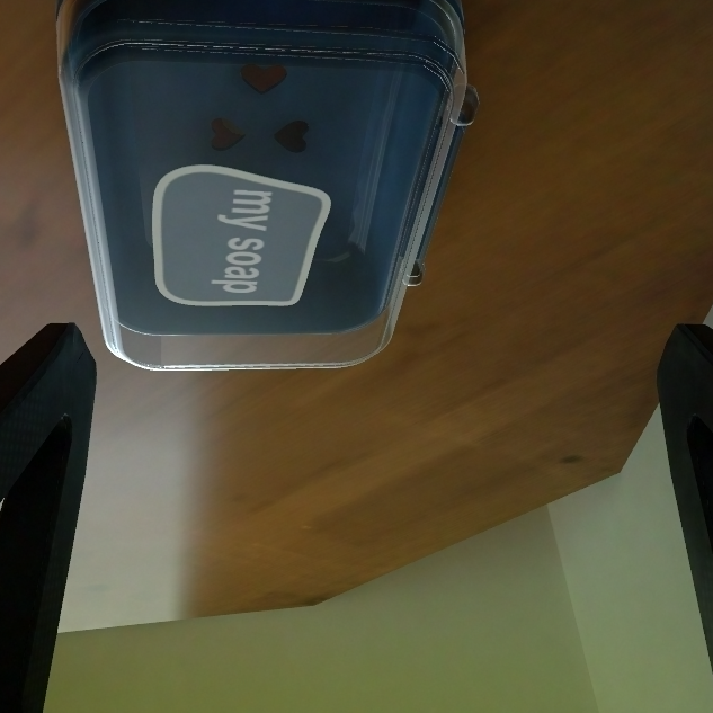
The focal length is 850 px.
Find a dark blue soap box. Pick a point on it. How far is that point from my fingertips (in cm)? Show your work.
Where the fingertips would meet: at (376, 351), depth: about 13.9 cm
Dark blue soap box: at (323, 29), depth: about 15.9 cm
Ahead = object depth - fingertip depth = 15.9 - 13.9 = 2.0 cm
Right of the fingertips: about -0.9 cm
Down from the fingertips: about -5.8 cm
Distance = sqrt(ahead^2 + right^2 + down^2) = sqrt(2.0^2 + (-0.9)^2 + (-5.8)^2) = 6.2 cm
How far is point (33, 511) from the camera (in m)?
0.123
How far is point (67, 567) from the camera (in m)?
0.128
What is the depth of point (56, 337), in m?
0.128
